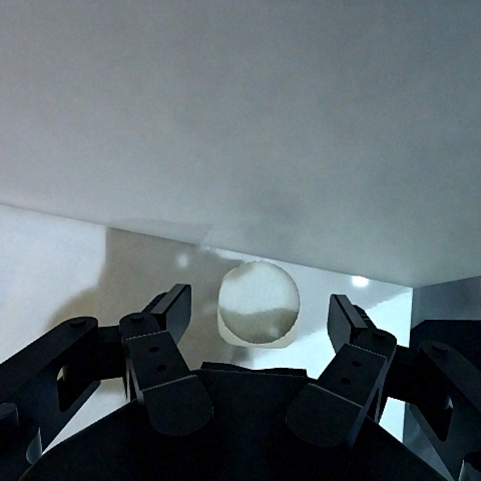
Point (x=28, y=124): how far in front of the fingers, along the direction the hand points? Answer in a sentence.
In the gripper's forward direction, the gap from the tips to point (x=28, y=124) measures 9 mm.
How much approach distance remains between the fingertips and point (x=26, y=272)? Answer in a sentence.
The forward distance from the fingertips along the gripper's axis to point (x=26, y=272) is 177 mm.
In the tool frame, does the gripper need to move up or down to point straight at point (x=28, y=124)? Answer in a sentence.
In gripper coordinates, pointing straight at point (x=28, y=124) requires the gripper to move up.
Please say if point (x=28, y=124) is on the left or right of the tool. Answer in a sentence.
Point (x=28, y=124) is positioned to the gripper's left.
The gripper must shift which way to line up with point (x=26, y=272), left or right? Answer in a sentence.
With the gripper as reference, point (x=26, y=272) sits to the left.
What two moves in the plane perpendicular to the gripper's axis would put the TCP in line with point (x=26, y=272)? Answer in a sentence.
To center point (x=26, y=272) on the tool axis, the gripper moves 280 mm to the left and 41 mm down.
